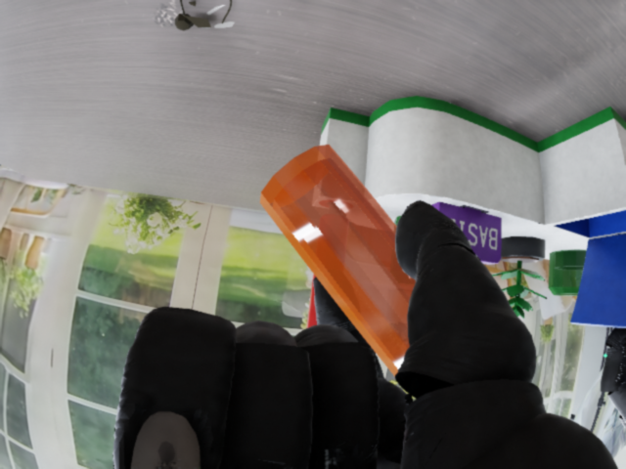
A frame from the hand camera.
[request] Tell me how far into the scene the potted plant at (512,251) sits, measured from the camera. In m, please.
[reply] ~0.210m
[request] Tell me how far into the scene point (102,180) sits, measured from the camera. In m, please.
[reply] ~0.441m
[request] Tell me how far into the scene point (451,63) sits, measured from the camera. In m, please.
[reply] ~0.127m
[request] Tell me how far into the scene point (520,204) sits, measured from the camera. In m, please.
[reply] ~0.162m
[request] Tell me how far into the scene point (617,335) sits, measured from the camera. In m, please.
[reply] ~0.120m
